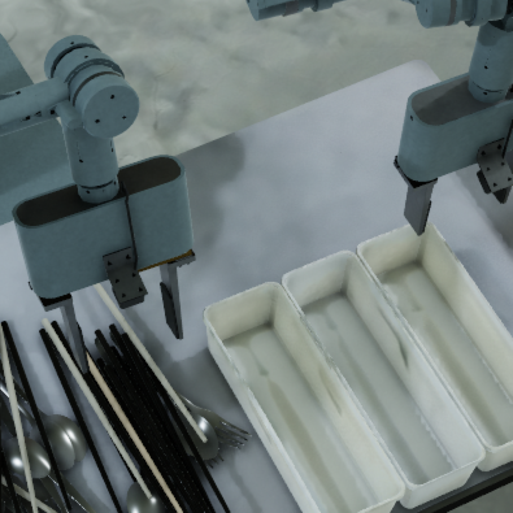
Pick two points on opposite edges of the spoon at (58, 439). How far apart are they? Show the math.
Real span ≈ 5.2 cm
Edge pixels: (52, 420), (69, 468)
Span in pixels = √((69 - 52)² + (468 - 420)²) = 51 px
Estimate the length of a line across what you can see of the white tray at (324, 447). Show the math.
Real span ≈ 9.8 cm
Edge pixels: (258, 434), (341, 382)
Span in pixels = √((341 - 258)² + (434 - 382)²) = 98 px
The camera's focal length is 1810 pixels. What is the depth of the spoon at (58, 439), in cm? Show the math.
Distance from the camera = focal length × real span / span in pixels = 1810 × 5.2 / 51 = 184.5 cm
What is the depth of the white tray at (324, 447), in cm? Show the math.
Distance from the camera = focal length × real span / span in pixels = 1810 × 9.8 / 98 = 181.0 cm
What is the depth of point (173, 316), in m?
1.706
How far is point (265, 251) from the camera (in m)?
1.949
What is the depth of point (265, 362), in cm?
186.9
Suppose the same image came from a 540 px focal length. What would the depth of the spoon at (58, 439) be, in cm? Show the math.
Distance from the camera = focal length × real span / span in pixels = 540 × 5.2 / 51 = 55.1 cm
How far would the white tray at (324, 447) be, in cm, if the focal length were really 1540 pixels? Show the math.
Distance from the camera = focal length × real span / span in pixels = 1540 × 9.8 / 98 = 154.0 cm
